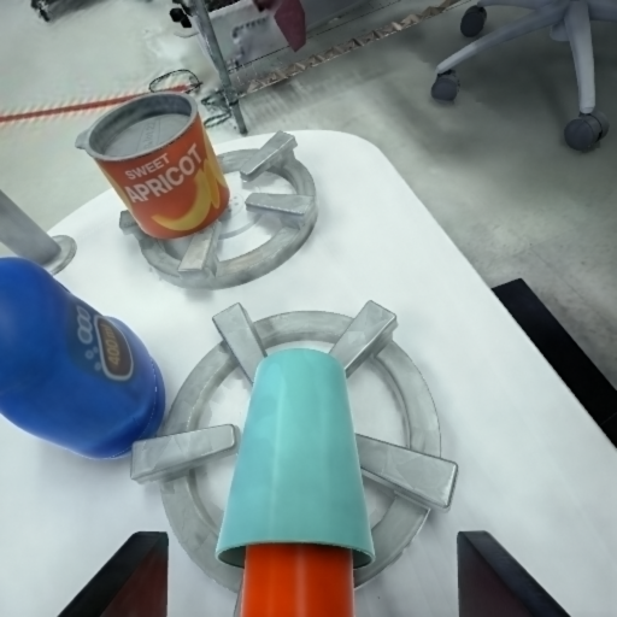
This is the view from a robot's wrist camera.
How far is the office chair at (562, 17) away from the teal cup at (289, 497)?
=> 49.7 inches.
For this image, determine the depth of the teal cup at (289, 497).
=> 4.4 inches.
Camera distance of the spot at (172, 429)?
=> 7.6 inches.
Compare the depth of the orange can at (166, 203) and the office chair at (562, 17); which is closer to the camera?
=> The orange can.
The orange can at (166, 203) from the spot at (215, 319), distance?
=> 3.0 inches.
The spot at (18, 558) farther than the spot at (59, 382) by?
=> 1.5 inches.
